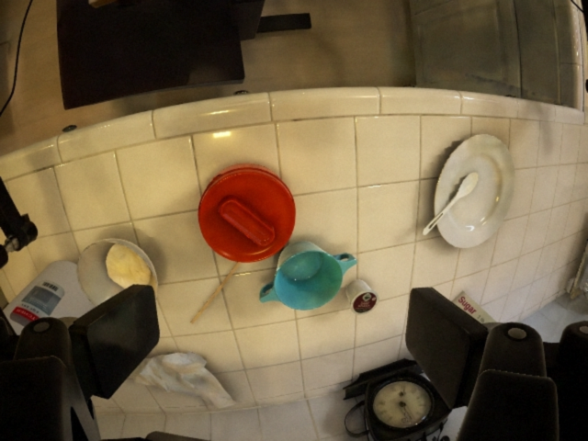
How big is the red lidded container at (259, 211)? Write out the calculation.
True size ≈ 12.4 cm
Edges: (225, 258), (269, 169)
Size in the image = √((269 - 225)² + (258 - 169)²) = 99 px
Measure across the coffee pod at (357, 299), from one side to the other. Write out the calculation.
True size ≈ 4.6 cm
Edges: (350, 307), (370, 287)
Size in the image = √((370 - 350)² + (307 - 287)²) = 28 px
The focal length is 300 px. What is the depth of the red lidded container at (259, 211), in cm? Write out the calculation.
Depth = focal length · true size / size in the image = 300 · 12.4 / 99 = 37.6 cm
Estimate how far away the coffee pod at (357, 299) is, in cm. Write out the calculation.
Depth = focal length · true size / size in the image = 300 · 4.6 / 28 = 49.3 cm
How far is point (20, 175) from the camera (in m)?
0.320
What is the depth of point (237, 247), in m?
0.370
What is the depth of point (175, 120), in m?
0.348
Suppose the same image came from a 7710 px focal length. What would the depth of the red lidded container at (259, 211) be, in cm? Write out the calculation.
Depth = focal length · true size / size in the image = 7710 · 12.4 / 99 = 965.7 cm
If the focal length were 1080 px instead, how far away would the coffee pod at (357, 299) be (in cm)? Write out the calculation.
Depth = focal length · true size / size in the image = 1080 · 4.6 / 28 = 177.4 cm
